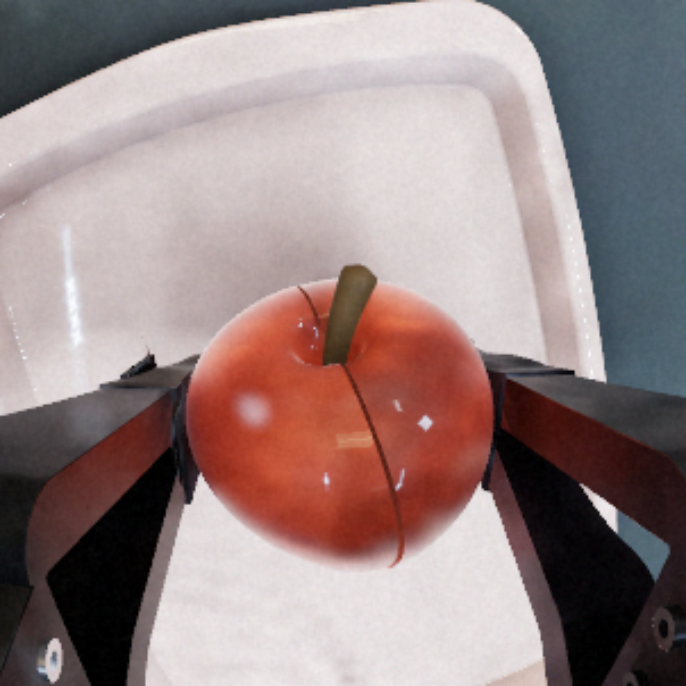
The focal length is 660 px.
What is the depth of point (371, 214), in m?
0.152
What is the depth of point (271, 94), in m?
0.143
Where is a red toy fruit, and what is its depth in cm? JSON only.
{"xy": [348, 387], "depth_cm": 9.1}
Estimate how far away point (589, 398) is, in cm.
8.5
